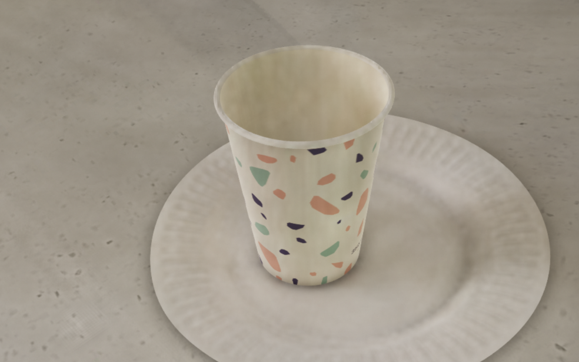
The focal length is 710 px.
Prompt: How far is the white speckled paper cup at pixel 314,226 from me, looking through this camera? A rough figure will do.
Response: 36 cm, roughly.

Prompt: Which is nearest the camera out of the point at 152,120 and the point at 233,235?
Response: The point at 233,235 is closer.

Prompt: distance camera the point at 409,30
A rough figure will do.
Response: The point at 409,30 sits about 62 cm away.

